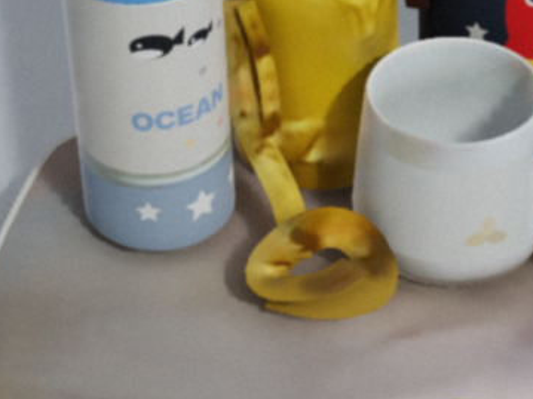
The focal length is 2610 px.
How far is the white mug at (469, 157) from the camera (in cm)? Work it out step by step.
Actual size ≈ 11.2 cm
Opposite edges: (433, 38), (505, 274)
Size in pixels = √((505 − 433)² + (274 − 38)²) = 247 px
Distance = focal length × actual size ÷ size in pixels = 2610 × 11.2 ÷ 247 = 118.3 cm
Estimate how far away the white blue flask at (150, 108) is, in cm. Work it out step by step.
Actual size ≈ 6.9 cm
Opposite edges: (74, 114), (228, 103)
Size in pixels = √((228 − 74)² + (114 − 103)²) = 154 px
Distance = focal length × actual size ÷ size in pixels = 2610 × 6.9 ÷ 154 = 116.9 cm
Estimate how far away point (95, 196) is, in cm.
118.6
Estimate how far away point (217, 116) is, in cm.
116.8
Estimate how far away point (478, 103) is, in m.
1.213
